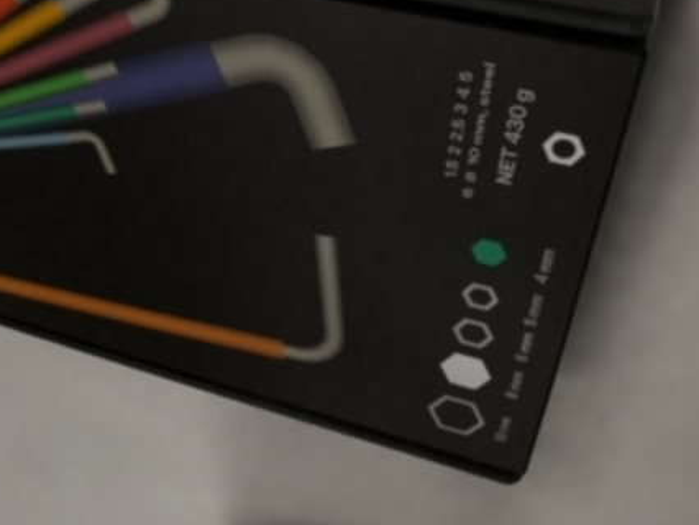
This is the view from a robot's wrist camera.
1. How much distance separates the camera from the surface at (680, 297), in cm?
Roughly 17.7 cm.
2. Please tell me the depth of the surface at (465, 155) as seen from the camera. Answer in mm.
Roughly 133 mm.
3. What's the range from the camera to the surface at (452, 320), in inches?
Roughly 6.1 in.
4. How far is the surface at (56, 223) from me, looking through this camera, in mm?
Roughly 171 mm.
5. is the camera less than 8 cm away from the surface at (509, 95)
No.
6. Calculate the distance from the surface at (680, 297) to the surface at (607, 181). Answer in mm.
Roughly 57 mm.
